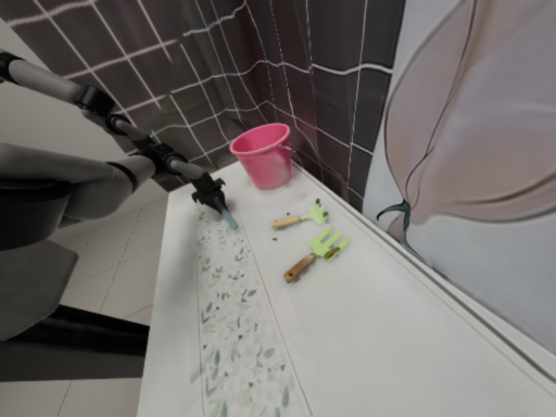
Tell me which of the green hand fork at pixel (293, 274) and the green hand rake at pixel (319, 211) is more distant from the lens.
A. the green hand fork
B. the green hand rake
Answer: B. the green hand rake
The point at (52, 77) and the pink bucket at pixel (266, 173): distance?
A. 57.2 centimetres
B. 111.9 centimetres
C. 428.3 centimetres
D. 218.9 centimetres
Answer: A. 57.2 centimetres
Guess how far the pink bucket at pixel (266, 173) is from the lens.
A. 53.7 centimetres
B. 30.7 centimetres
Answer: A. 53.7 centimetres
